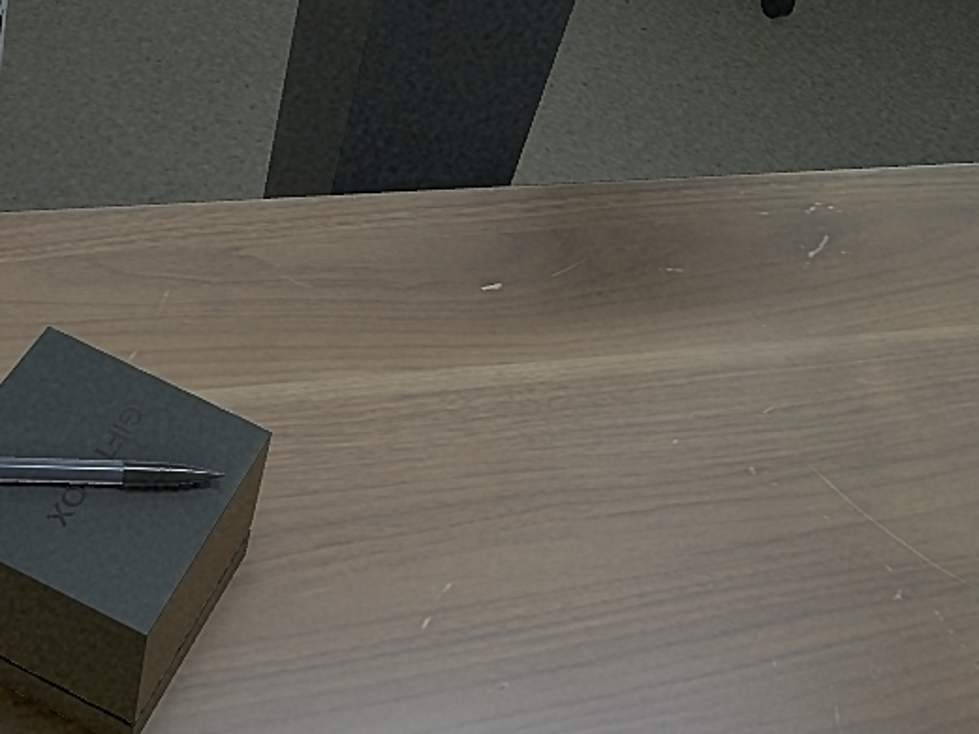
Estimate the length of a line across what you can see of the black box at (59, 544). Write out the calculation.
Real size ≈ 10.4 cm
Opposite edges: (2, 656), (148, 373)
Apparent size = √((148 − 2)² + (656 − 373)²) = 318 px
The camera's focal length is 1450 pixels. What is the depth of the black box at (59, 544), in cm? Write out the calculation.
Depth = focal length × real size ÷ apparent size = 1450 × 10.4 ÷ 318 = 47.4 cm
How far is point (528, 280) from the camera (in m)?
0.67
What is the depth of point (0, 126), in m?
1.94
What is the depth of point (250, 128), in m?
2.02
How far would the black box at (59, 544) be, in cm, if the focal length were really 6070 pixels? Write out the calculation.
Depth = focal length × real size ÷ apparent size = 6070 × 10.4 ÷ 318 = 198.5 cm
